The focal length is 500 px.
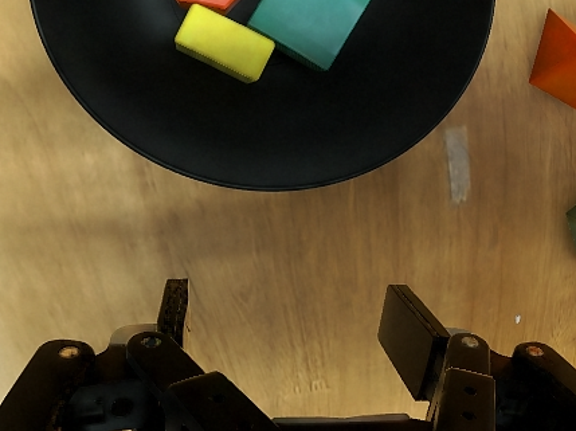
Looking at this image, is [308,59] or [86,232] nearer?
[308,59]

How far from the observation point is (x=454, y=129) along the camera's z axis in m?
0.253

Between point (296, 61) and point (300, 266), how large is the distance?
0.341 ft

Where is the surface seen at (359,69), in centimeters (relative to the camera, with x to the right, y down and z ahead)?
(3.4, -6.7, 22.4)

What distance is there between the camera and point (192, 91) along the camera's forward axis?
21.7cm

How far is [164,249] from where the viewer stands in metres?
0.247

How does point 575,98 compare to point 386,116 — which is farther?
point 575,98

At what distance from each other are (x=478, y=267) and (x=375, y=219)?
74 millimetres

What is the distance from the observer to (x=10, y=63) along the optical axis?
209 millimetres

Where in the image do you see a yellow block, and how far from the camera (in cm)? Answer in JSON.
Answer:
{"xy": [198, 26], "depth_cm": 18.8}

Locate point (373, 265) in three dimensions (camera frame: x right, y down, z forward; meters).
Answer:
(0.047, 0.026, 0.267)

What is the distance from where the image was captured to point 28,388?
0.085 m

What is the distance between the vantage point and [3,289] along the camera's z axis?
0.240 meters

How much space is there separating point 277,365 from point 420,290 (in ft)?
0.302

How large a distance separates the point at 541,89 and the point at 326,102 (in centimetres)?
12.9

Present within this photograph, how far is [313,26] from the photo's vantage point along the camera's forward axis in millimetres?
197

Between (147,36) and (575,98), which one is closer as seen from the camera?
(147,36)

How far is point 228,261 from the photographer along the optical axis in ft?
0.834
